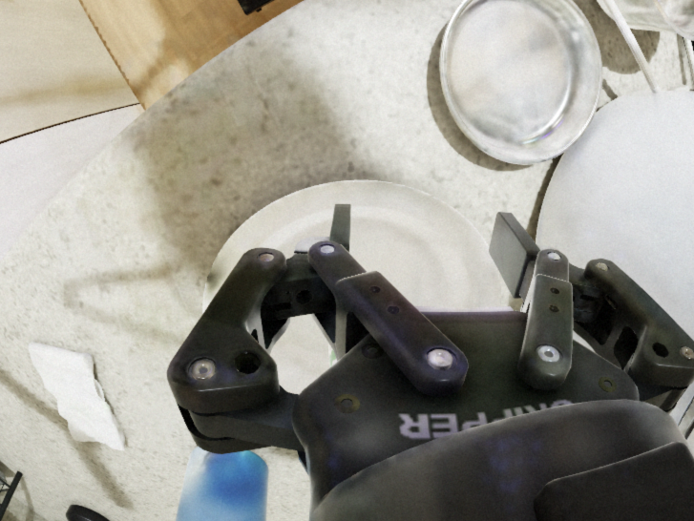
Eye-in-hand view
What's the distance to the black dish rack at <16, 481> from the camera position?
A: 22.0 cm
B: 45.2 cm
Answer:
B
What's the distance to the silver metal bowl at <508, 104> from the camera position?
A: 5.4 cm
B: 11.6 cm
C: 24.7 cm
Answer:
C
What's the distance to the paper towel at <86, 407> from the camera position?
A: 76.2 cm
B: 35.3 cm
Answer:
B
What's the distance to the spot at pixel <84, 352> from the camera position?
A: 33.0 cm
B: 64.9 cm
Answer:
A
What's the distance to the spot at pixel <161, 149> from the camera position?
A: 24.7 cm
B: 12.6 cm
Answer:
A
What's the distance to the spot at pixel <79, 392> from the camera position?
A: 64.3 cm
B: 225.8 cm
C: 34.3 cm
D: 120.5 cm
Answer:
C
